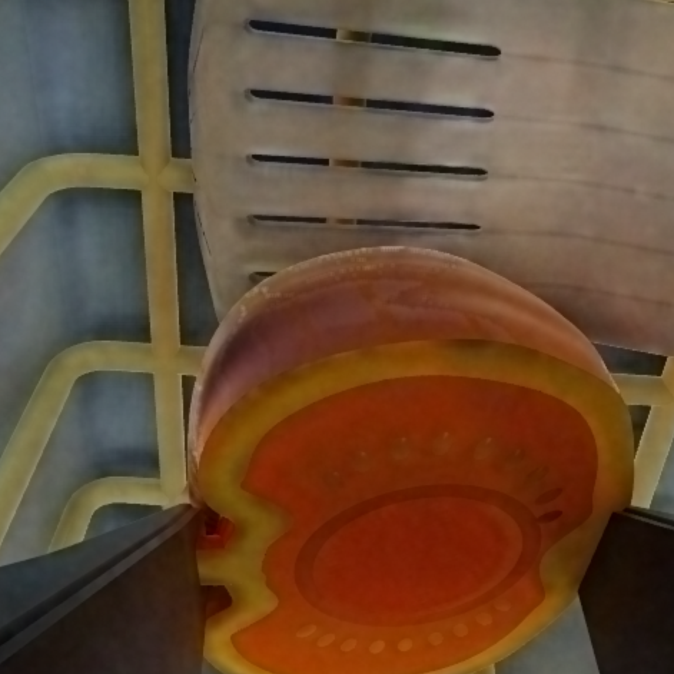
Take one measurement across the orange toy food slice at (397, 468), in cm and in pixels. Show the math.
Real size ≈ 4.2 cm
Edge pixels: (188, 488), (633, 446)
Size in pixels = √((633 − 188)² + (488 − 446)²) = 447 px
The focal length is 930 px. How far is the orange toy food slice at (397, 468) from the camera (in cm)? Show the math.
Distance = focal length × real size / size in pixels = 930 × 4.2 / 447 = 8.7 cm
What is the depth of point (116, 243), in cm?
13.5
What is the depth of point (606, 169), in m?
0.100
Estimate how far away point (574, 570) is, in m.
0.102
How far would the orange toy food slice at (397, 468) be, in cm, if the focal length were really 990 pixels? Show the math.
Distance = focal length × real size / size in pixels = 990 × 4.2 / 447 = 9.3 cm
